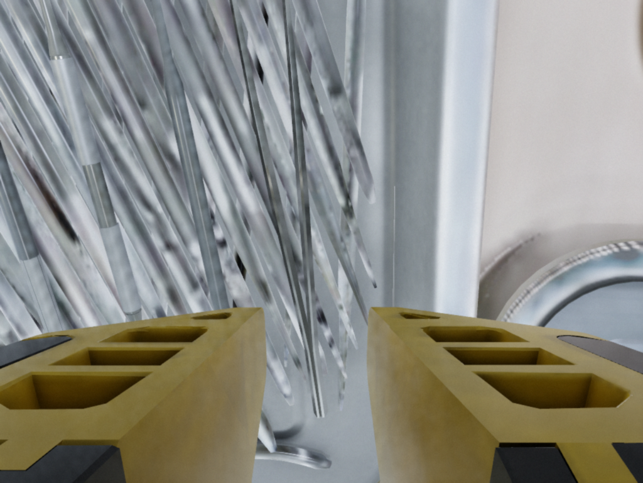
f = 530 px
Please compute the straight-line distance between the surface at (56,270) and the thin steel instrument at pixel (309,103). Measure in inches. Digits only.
3.6

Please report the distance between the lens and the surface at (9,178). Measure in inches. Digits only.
5.7

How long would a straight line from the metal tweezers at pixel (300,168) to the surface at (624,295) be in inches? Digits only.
4.5

